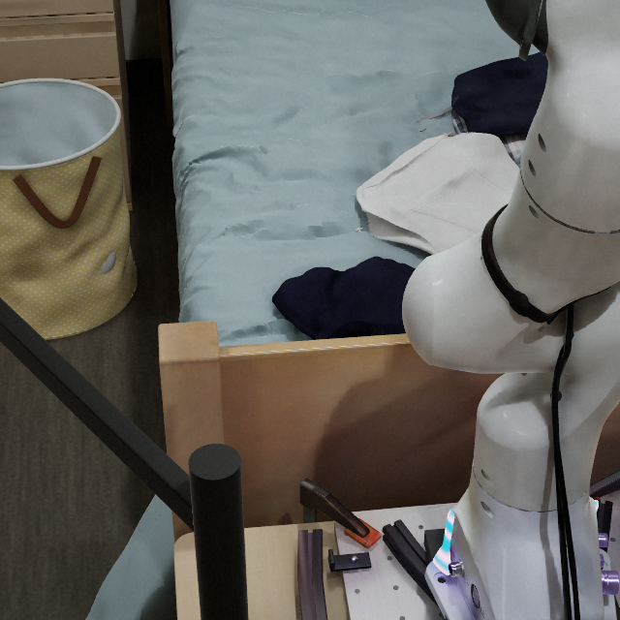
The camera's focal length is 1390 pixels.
A string stretched from the surface at (162, 383) to the surface at (325, 107) would measure 0.9 m.
The camera is separated from the surface at (515, 125) by 2.1 m.
The surface at (491, 117) has a depth from the camera of 2.1 m.
